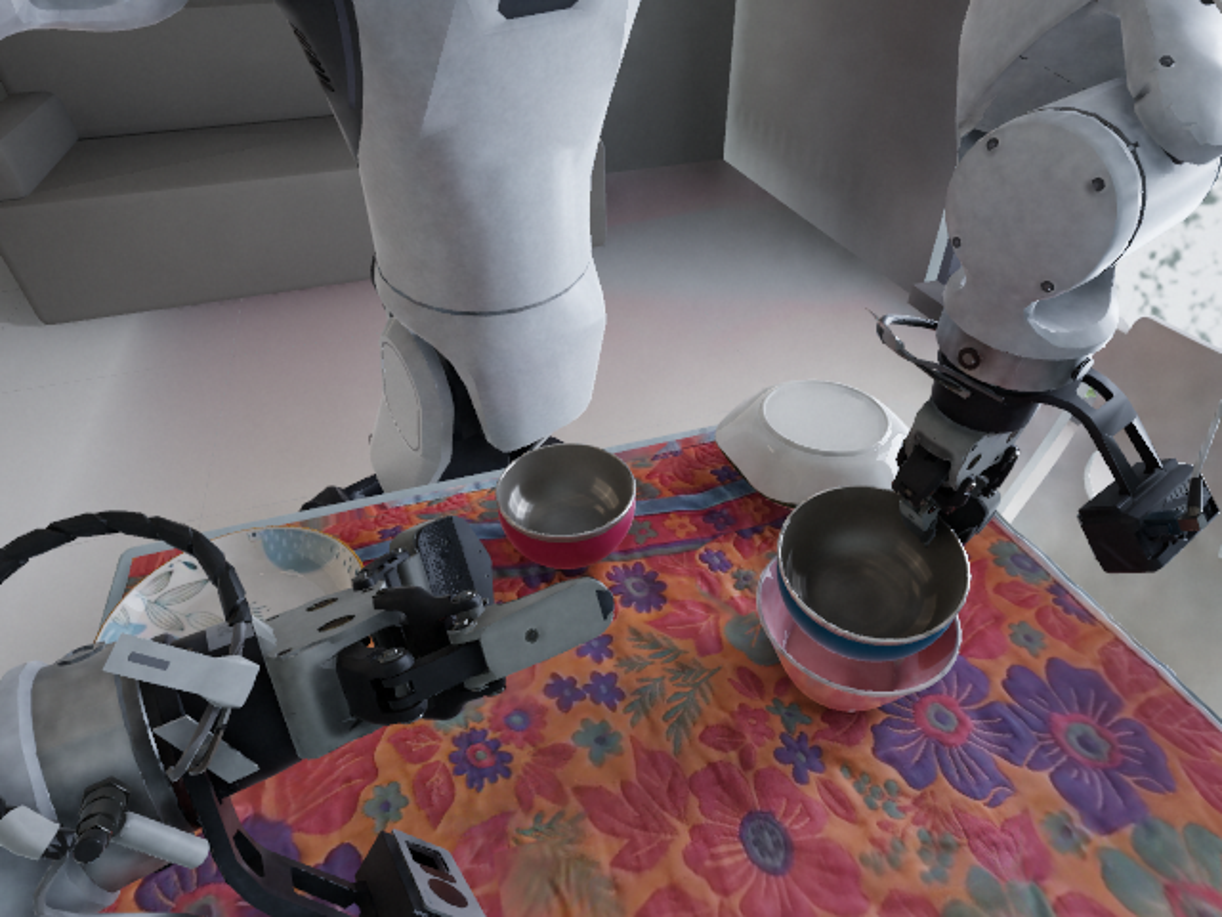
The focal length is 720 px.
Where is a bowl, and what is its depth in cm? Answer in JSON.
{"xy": [863, 574], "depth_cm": 53.1}
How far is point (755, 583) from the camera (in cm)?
61.9
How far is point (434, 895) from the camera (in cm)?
25.7
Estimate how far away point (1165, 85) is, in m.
0.273
